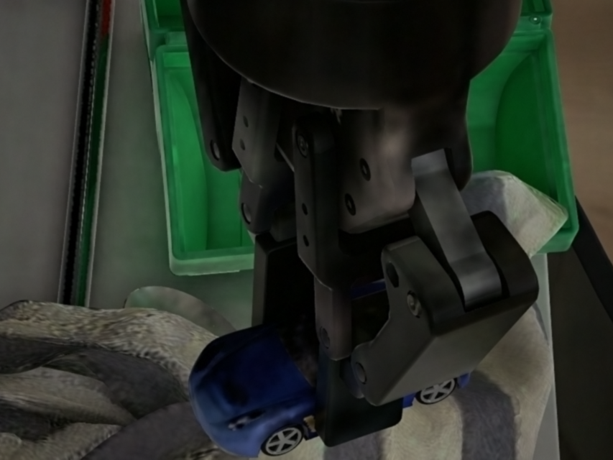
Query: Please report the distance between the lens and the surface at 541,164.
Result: 0.909 metres
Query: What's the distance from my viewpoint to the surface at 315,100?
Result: 0.565 metres
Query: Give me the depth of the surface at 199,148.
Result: 0.920 metres
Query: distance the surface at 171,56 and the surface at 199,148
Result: 0.040 metres
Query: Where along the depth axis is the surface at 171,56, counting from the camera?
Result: 0.896 metres
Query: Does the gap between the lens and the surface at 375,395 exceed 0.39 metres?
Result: yes
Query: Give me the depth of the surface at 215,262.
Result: 0.875 metres
